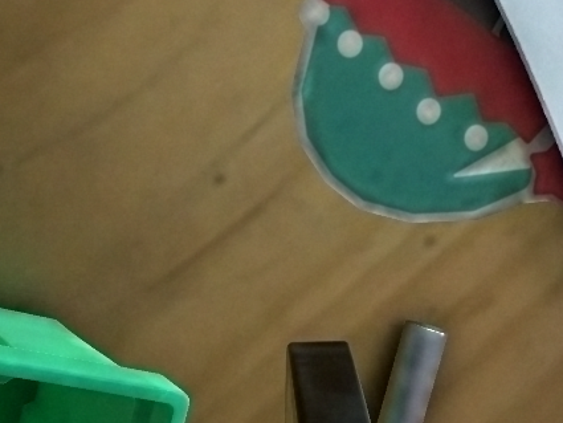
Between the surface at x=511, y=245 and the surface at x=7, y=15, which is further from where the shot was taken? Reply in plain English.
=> Of the surface at x=7, y=15 and the surface at x=511, y=245, the one farther from the camera is the surface at x=511, y=245.
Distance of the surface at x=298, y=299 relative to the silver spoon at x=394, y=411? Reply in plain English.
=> As the crow flies, the silver spoon at x=394, y=411 to the surface at x=298, y=299 is 2.8 cm.
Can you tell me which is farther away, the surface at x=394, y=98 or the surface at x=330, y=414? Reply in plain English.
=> Ranking the surface at x=394, y=98 and the surface at x=330, y=414 by depth, the farther comes out as the surface at x=394, y=98.
